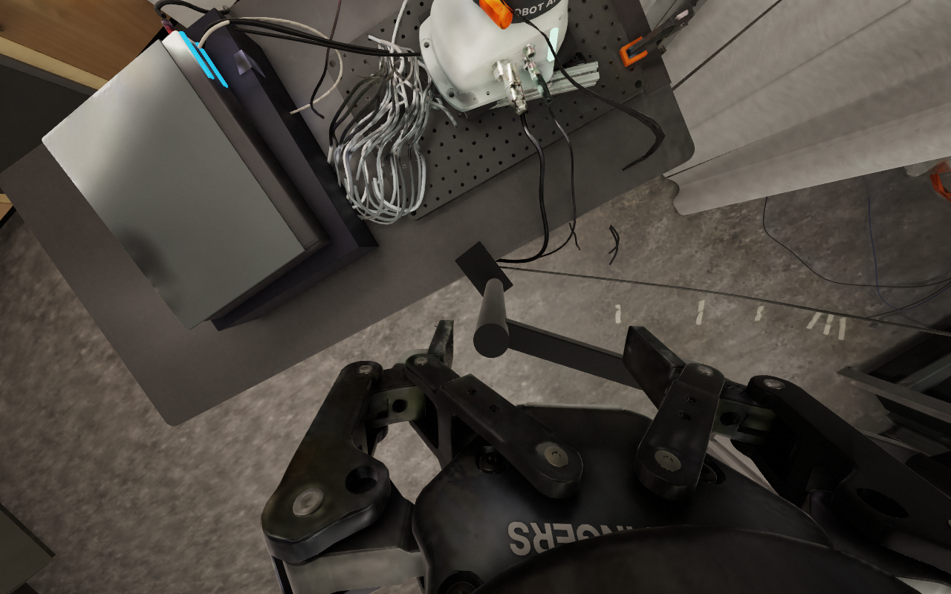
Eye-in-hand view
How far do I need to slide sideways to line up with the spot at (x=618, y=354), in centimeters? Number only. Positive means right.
+10.9
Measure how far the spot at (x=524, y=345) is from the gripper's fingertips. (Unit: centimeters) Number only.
13.9
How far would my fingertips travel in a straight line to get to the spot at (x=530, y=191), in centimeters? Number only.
44.8
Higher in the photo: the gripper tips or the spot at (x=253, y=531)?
the gripper tips
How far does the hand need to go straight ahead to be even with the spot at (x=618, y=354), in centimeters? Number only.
12.4
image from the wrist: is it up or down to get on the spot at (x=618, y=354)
down
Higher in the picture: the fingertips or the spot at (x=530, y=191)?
the spot at (x=530, y=191)
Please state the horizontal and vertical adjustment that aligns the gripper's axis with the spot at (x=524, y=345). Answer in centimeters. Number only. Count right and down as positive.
[+1.3, +7.3]
